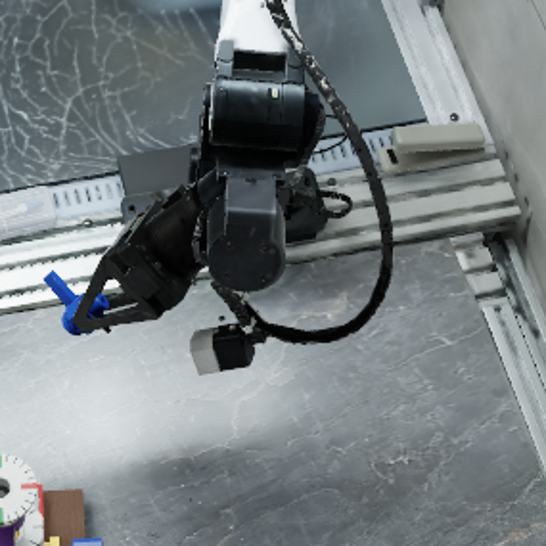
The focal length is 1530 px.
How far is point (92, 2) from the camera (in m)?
1.675
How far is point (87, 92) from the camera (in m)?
1.616
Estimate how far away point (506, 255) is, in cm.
162.4
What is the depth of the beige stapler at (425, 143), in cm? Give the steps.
True size: about 11.1 cm
Endpoints: (377, 153), (482, 132)
Apparent size = sqrt((482 - 377)^2 + (153 - 132)^2) = 107 px
Distance from the camera = focal length * true size / apparent size = 1530 * 11.1 / 107 = 158.7 cm
